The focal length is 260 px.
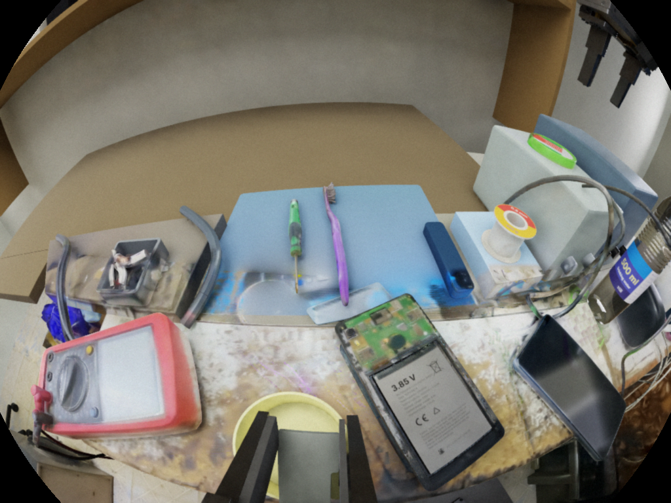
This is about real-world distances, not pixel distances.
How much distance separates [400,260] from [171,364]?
0.223m

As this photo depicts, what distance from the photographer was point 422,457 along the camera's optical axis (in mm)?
123

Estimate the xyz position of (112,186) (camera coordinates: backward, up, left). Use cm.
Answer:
(-39.2, 14.0, 48.0)

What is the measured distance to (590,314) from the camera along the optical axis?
0.640 ft

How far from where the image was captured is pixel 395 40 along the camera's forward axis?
20.96 inches

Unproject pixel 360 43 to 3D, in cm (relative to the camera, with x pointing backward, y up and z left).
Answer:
(-53.8, 56.9, -6.7)

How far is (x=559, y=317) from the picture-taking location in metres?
0.191

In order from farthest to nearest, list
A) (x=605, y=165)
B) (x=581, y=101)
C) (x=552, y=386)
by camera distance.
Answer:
(x=581, y=101), (x=605, y=165), (x=552, y=386)

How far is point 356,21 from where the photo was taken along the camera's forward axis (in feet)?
1.601

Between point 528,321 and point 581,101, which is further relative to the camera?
point 581,101

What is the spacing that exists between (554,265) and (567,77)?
1.021 m

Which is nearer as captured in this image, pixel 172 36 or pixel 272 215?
pixel 272 215

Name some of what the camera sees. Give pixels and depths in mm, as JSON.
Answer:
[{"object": "black smartphone", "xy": [590, 390], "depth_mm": 128}, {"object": "phone battery", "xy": [412, 385], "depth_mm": 160}, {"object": "small box", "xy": [461, 228], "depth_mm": 261}, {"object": "purple toothbrush", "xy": [327, 192], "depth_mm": 317}, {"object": "red multimeter", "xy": [108, 402], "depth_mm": 108}]

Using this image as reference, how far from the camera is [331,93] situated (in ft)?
2.124

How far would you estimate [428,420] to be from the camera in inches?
5.57

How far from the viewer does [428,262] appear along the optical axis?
0.832 ft

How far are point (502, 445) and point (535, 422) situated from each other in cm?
3.9

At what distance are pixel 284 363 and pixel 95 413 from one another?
0.159 m
